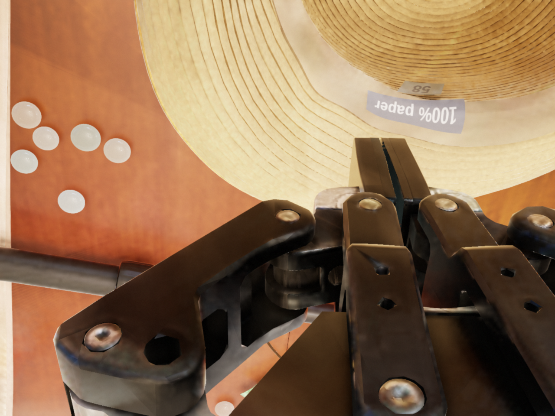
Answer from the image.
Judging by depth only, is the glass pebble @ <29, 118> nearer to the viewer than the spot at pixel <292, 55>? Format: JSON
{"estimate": false}
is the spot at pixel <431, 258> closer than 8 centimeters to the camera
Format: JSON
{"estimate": false}
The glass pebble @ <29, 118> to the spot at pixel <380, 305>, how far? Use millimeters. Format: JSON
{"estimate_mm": 356}
